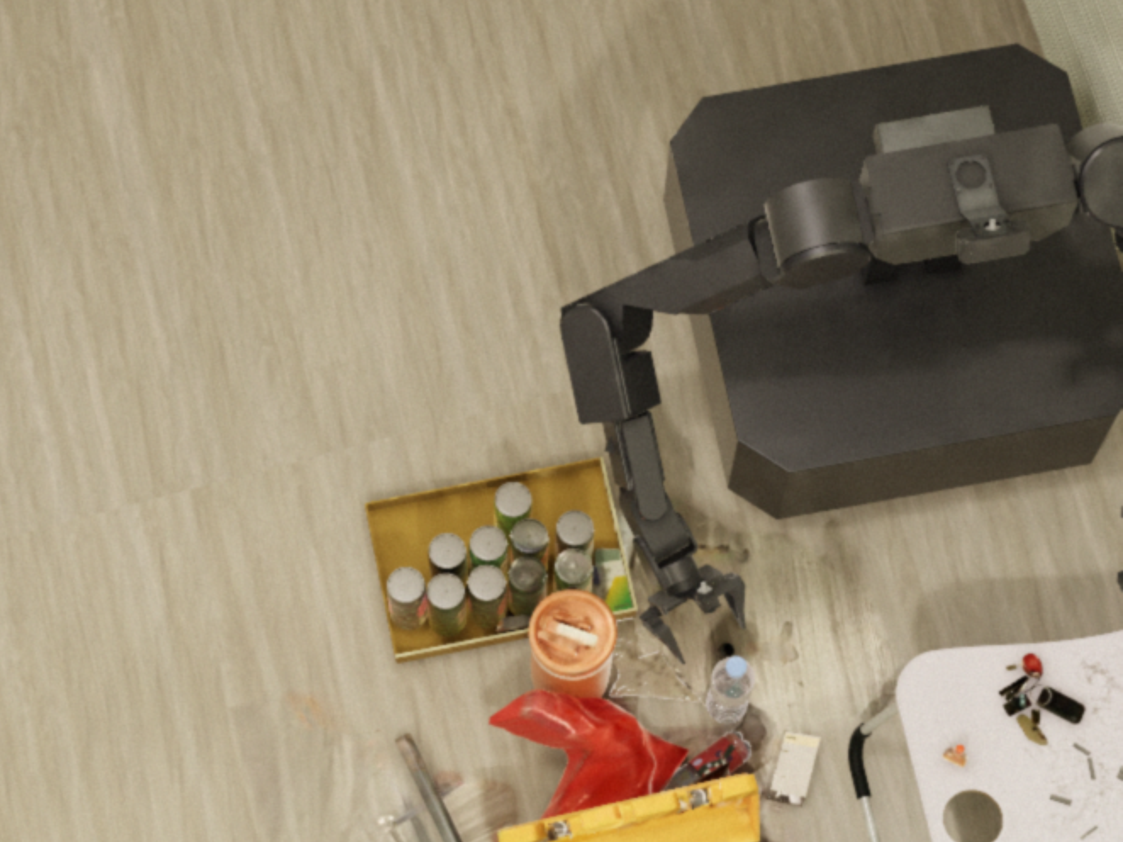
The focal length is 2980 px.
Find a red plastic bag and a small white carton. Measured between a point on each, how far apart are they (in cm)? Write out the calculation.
Red plastic bag: at (606, 754), depth ≈ 427.5 cm
Small white carton: at (801, 746), depth ≈ 436.5 cm
Offset in the image plane ≈ 29.0 cm
Depth offset = 436.5 − 427.5 = 9.0 cm
Distance = √(offset in the image plane² + depth offset²) = √(29.0² + 9.0²) = 30.4 cm
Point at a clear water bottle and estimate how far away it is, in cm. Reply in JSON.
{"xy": [726, 710], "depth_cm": 431.9}
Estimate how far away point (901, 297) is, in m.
4.334
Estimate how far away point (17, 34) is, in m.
4.773
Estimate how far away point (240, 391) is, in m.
4.572
